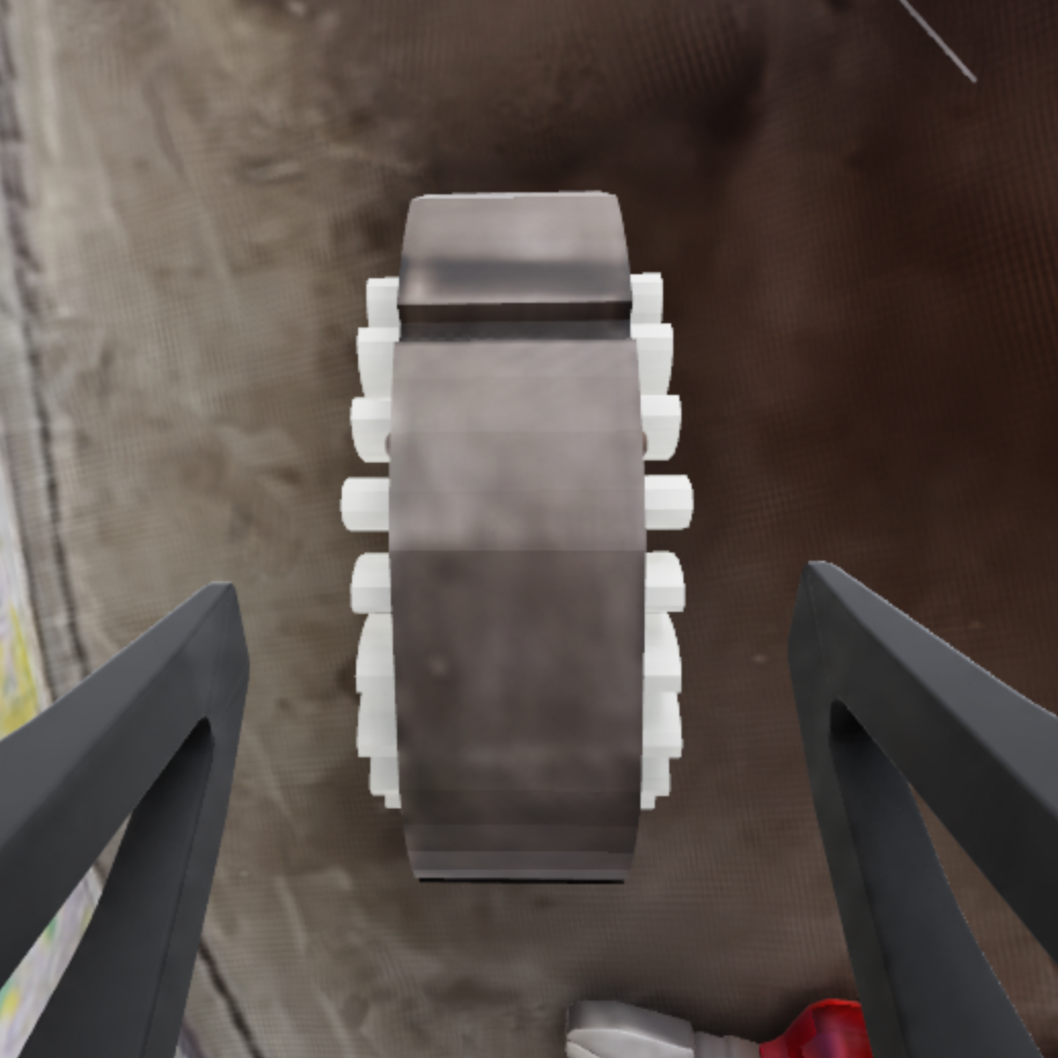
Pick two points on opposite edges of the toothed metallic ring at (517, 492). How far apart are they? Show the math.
Physical size ≈ 8.4 cm
Endpoints: (517, 192), (517, 883)
Size in the image = 883 − 192 = 691 px
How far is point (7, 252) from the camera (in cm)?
19.5
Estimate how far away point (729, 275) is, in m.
0.193
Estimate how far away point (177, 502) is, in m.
0.208
